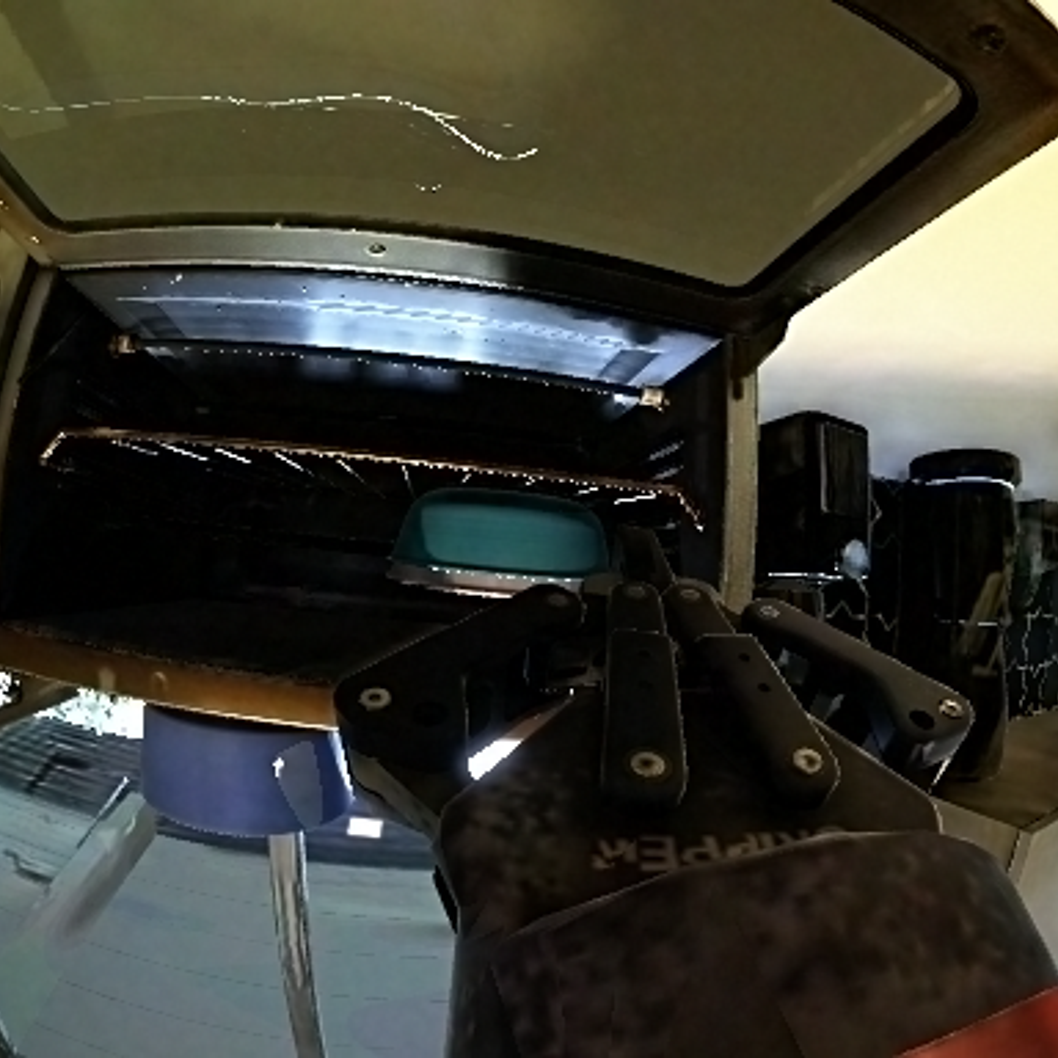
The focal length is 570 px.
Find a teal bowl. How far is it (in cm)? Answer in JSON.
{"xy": [513, 541], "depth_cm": 23.9}
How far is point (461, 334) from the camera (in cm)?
28.0
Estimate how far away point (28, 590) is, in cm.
18.9
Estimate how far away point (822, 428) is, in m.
0.523
